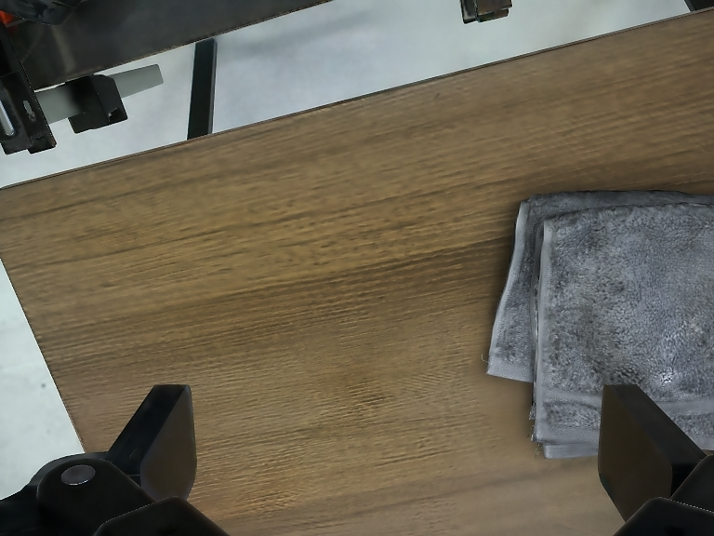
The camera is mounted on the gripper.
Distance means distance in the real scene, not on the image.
how far away is pixel (564,389) from pixel (233,256) Answer: 9.4 inches
Which is closer to the camera if you compare pixel (450,0) and pixel (642,277)? Answer: Pixel (642,277)
what is distance of pixel (352,280) to the camera Answer: 20.1 inches
What depth does the camera see pixel (564,389) at? Answer: 19.9 inches
What depth does the camera see pixel (233,256) at? Answer: 20.2 inches
Is the separation between pixel (248,100) and the camera under 87 inches? (yes/no) Answer: Yes
